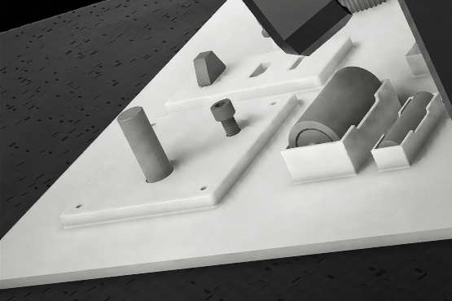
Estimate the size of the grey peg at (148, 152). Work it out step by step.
True span: about 4.5 cm
Opposite edges: (127, 109), (162, 179)
Span in the image = sqrt((162 - 127)^2 + (179 - 109)^2) = 78 px
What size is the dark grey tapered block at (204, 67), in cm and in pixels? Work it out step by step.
True span: about 1.9 cm
Opposite edges: (194, 58), (216, 79)
Span in the image = sqrt((216 - 194)^2 + (79 - 58)^2) = 30 px
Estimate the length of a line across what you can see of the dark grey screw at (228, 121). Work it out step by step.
True span: about 2.2 cm
Opposite edges: (218, 100), (235, 135)
Span in the image = sqrt((235 - 218)^2 + (135 - 100)^2) = 39 px
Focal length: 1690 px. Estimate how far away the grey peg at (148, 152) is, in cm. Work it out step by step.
Distance = focal length * true span / span in the image = 1690 * 4.5 / 78 = 97.5 cm
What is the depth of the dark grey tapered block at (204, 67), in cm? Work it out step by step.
Distance = focal length * true span / span in the image = 1690 * 1.9 / 30 = 107.0 cm
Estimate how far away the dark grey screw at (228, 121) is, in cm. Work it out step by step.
Distance = focal length * true span / span in the image = 1690 * 2.2 / 39 = 95.3 cm
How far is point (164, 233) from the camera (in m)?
0.911
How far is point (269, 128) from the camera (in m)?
0.964
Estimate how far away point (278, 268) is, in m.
0.837
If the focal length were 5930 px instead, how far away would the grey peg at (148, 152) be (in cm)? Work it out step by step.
Distance = focal length * true span / span in the image = 5930 * 4.5 / 78 = 342.1 cm
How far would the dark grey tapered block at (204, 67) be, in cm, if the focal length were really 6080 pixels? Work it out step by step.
Distance = focal length * true span / span in the image = 6080 * 1.9 / 30 = 385.1 cm
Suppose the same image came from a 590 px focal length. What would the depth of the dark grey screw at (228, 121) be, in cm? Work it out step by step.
Distance = focal length * true span / span in the image = 590 * 2.2 / 39 = 33.3 cm
